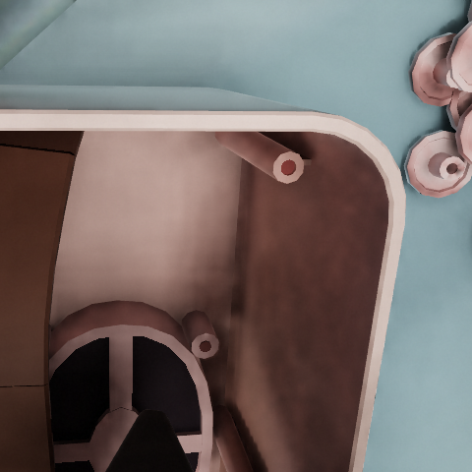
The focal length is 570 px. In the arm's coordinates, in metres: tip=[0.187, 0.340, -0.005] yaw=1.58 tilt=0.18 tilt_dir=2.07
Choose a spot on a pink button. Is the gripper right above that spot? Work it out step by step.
Pink button: pixel (446, 165)
Where the gripper would land: (140, 373)
Gap right in the picture ≈ 0.069 m
Gap up in the picture ≈ 0.047 m
Picture right, in the arm's axes = (cos(yaw), sin(yaw)) = (cos(1.58), sin(1.58)) = (-0.009, 1.000)
Picture up, in the arm's axes = (-sin(yaw), cos(yaw)) = (-1.000, -0.009)
Move = gap right · picture right + gap up · picture up = 0.069 · (-0.009, 1.000) + 0.047 · (-1.000, -0.009) = (-0.048, 0.069) m
Target = tip + move = (0.187, 0.340) + (-0.048, 0.069) = (0.139, 0.409) m
Length of the move = √((-0.048)² + 0.069²) = 0.084 m
Lined up (within 0.02 m)? 0.084 ≥ 0.02, so no
